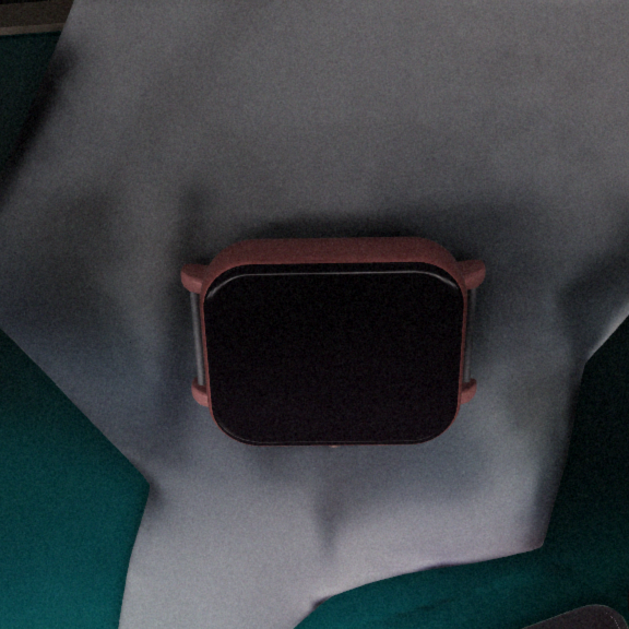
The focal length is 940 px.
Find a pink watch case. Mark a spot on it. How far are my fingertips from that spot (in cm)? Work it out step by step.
Where the fingertips would meet: pixel (291, 557), depth ≈ 11.7 cm
Pink watch case: pixel (368, 351), depth ≈ 16.5 cm
Forward = object depth − fingertip depth = 16.5 − 11.7 = 4.8 cm
Right of the fingertips ≈ 1.3 cm
Down from the fingertips ≈ -2.4 cm
Total distance = √(forward² + right² + down²) = √(4.8² + 1.3² + (-2.4)²) = 5.5 cm
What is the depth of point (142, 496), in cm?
20.5
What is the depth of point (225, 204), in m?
0.17
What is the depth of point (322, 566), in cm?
20.3
